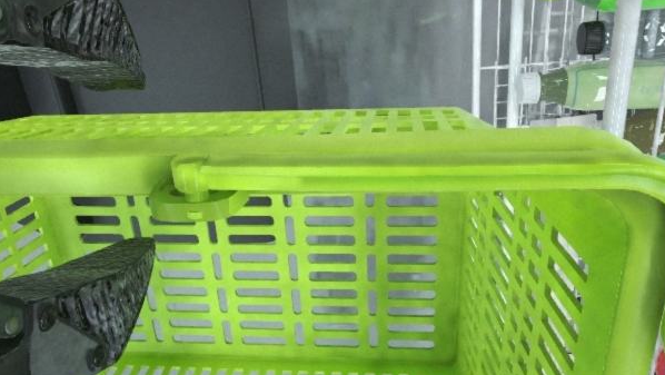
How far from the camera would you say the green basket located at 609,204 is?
5.9 inches
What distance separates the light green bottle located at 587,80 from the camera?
21.0 inches
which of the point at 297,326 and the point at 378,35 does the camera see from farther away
The point at 297,326
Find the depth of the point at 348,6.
36.5 inches
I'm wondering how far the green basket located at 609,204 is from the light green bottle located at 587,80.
17.1 inches
